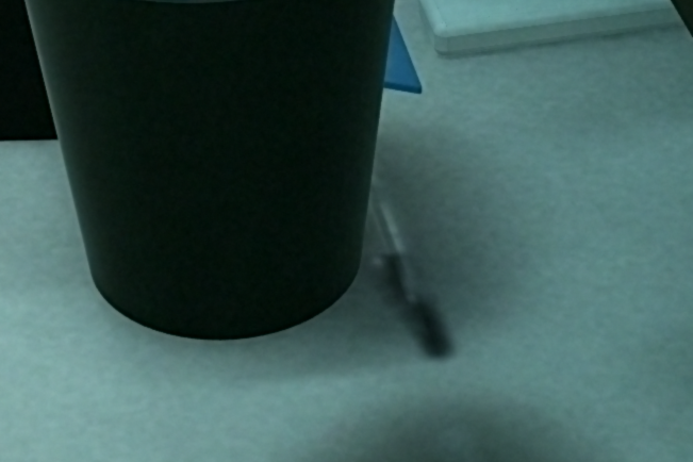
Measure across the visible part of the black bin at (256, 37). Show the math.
Actual span ≈ 23.5 cm
Edges: (35, 45), (382, 90)
Apparent span = √((382 - 35)² + (90 - 45)²) = 350 px
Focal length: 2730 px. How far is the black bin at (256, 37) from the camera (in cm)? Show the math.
Depth = focal length · actual span / apparent span = 2730 · 23.5 / 350 = 183.3 cm
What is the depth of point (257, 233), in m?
1.833
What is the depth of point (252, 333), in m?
1.893
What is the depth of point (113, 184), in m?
1.834
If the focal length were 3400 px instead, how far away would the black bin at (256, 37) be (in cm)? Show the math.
Depth = focal length · actual span / apparent span = 3400 · 23.5 / 350 = 228.3 cm
